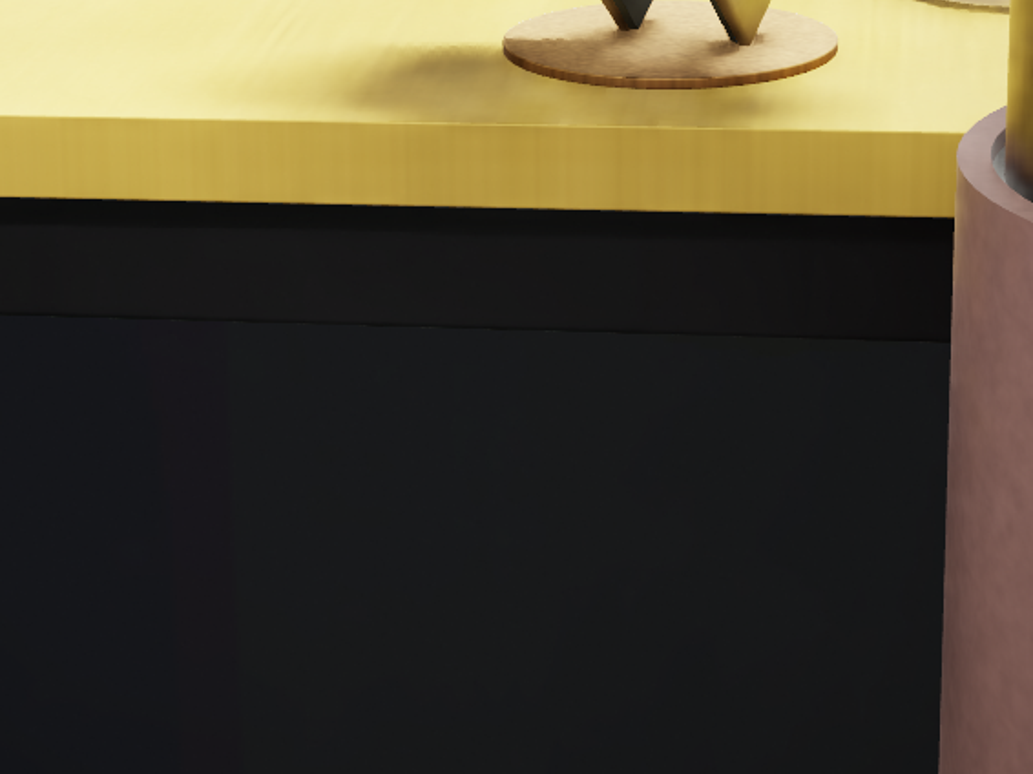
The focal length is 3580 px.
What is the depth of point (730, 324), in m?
1.020
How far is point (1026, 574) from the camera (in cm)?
72.2
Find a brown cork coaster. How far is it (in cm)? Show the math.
Pixel: (595, 57)
Edges: (502, 44), (837, 44)
Size in the image = 837 - 502 = 335 px
Physical size ≈ 10.0 cm
Depth = focal length × physical size / size in the image = 3580 × 10.0 / 335 = 106.9 cm
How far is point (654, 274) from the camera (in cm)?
101.9
